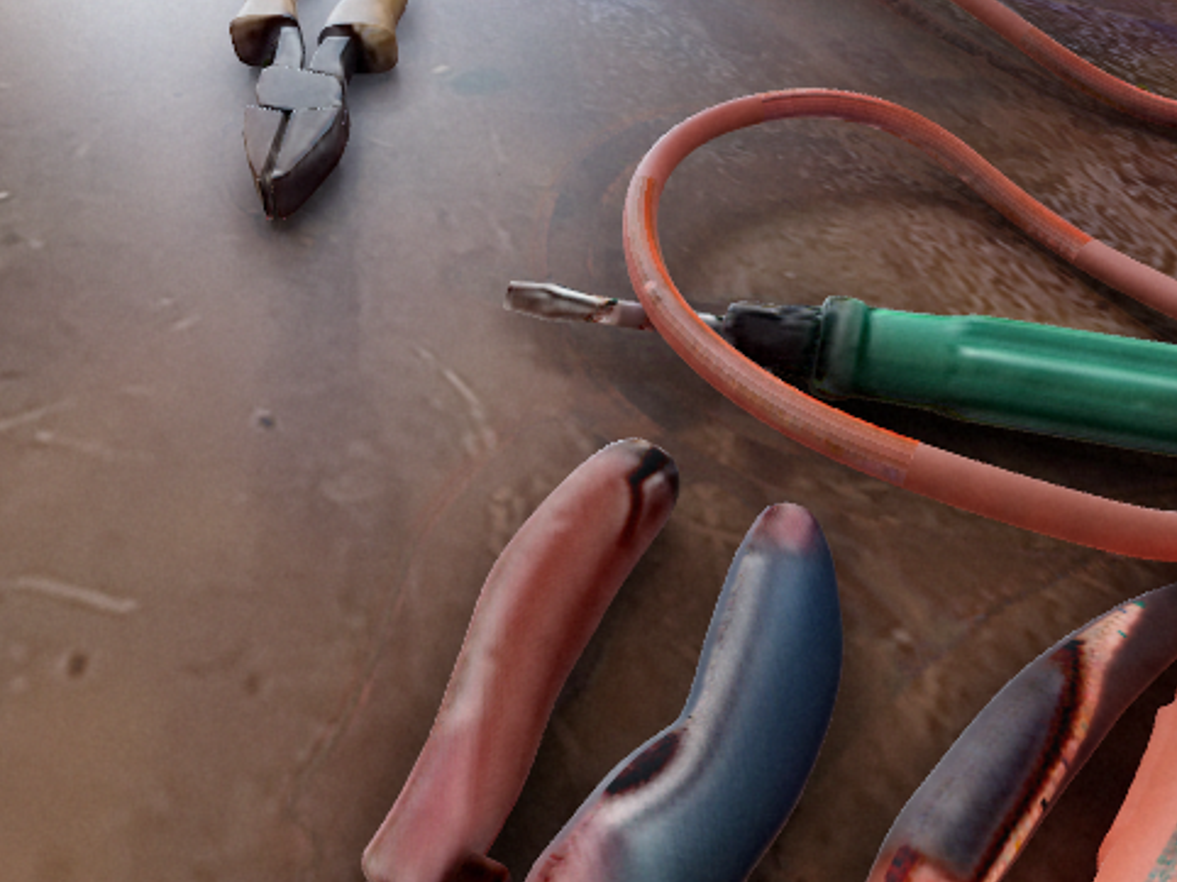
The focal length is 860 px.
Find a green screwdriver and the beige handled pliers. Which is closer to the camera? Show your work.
Green screwdriver: pixel (1085, 365), depth ≈ 15.7 cm
Beige handled pliers: pixel (291, 172), depth ≈ 20.6 cm
Compare the depths: 15.7 < 20.6
Closer: green screwdriver
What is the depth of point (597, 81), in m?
0.274
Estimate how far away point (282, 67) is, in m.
0.244
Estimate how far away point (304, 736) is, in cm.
12.5
